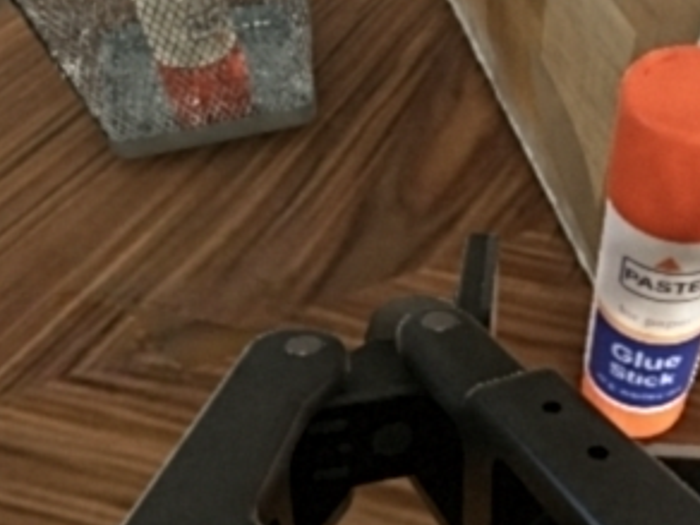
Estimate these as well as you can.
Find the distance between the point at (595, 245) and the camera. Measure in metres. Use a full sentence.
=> The range from the camera to the point at (595, 245) is 0.218 meters.
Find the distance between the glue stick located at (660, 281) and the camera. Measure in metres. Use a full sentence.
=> The range from the camera to the glue stick located at (660, 281) is 0.148 meters.
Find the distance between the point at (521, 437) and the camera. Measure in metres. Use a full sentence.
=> The range from the camera to the point at (521, 437) is 0.085 meters.
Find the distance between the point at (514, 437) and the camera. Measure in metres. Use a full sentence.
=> The range from the camera to the point at (514, 437) is 0.086 meters.
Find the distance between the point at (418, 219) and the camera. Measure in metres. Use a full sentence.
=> The range from the camera to the point at (418, 219) is 0.253 meters.
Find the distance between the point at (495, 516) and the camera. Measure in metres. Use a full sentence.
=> The range from the camera to the point at (495, 516) is 0.096 meters.
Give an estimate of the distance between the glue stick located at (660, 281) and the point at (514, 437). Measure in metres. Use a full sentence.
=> The glue stick located at (660, 281) and the point at (514, 437) are 0.076 meters apart.
